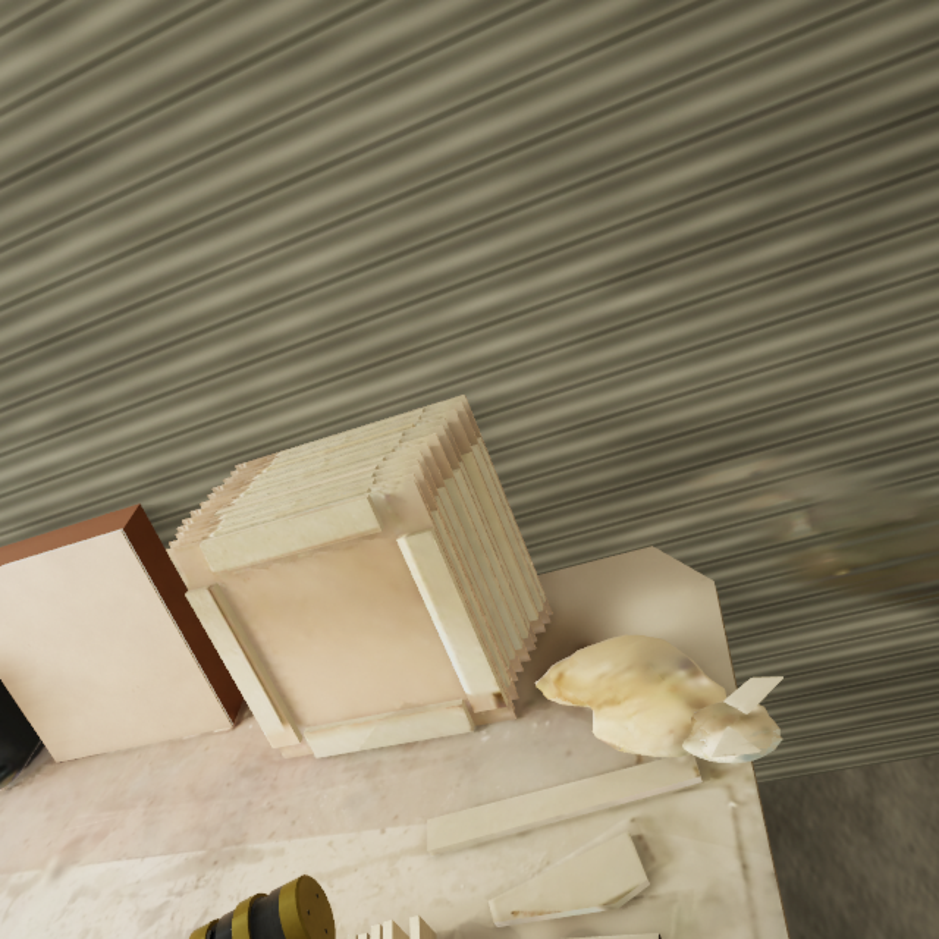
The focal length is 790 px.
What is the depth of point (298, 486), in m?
1.27
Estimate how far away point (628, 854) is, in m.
1.04
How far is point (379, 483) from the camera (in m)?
1.18
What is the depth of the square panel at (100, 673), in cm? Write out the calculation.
Physical span ≈ 44.5 cm
Opposite edges: (33, 556), (141, 745)
Apparent span = √((141 − 33)² + (745 − 556)²) = 218 px
Depth = focal length × physical span ÷ apparent span = 790 × 44.5 ÷ 218 = 161.3 cm
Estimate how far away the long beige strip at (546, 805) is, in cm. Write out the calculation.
Physical span ≈ 41.1 cm
Opposite edges: (427, 838), (698, 765)
Apparent span = √((698 − 427)² + (838 − 765)²) = 281 px
Depth = focal length × physical span ÷ apparent span = 790 × 41.1 ÷ 281 = 115.5 cm
